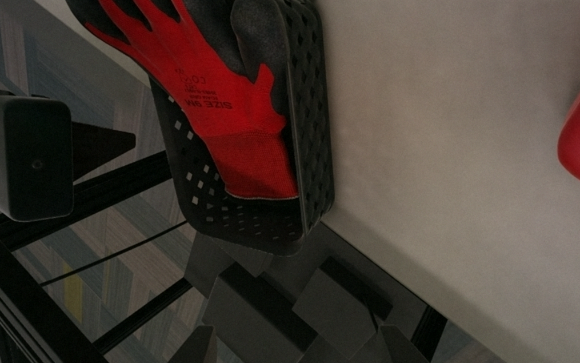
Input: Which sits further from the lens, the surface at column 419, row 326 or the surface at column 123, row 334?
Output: surface at column 123, row 334
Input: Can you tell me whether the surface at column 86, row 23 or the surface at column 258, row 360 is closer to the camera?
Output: surface at column 86, row 23
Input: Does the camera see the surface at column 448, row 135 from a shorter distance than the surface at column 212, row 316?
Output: yes
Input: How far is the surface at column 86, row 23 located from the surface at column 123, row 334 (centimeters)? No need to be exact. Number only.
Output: 67
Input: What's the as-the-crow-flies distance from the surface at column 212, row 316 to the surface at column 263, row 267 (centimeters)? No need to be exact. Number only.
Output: 17
